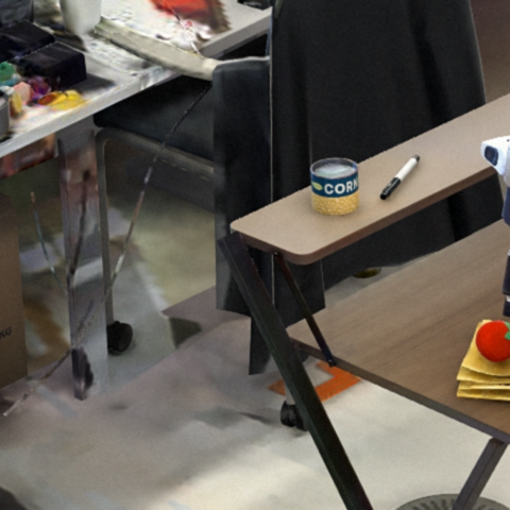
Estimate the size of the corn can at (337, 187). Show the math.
True size ≈ 6.4 cm
Edge pixels: (311, 187), (359, 187)
Size in pixels = 359 - 311 = 48 px
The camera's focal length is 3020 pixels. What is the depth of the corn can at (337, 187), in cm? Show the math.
Distance from the camera = focal length · true size / size in pixels = 3020 · 6.4 / 48 = 402.7 cm
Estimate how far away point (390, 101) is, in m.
5.081
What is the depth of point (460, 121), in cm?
430.1
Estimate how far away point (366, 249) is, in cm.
516.7
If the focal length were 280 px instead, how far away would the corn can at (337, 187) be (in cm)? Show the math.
Distance from the camera = focal length · true size / size in pixels = 280 · 6.4 / 48 = 37.3 cm
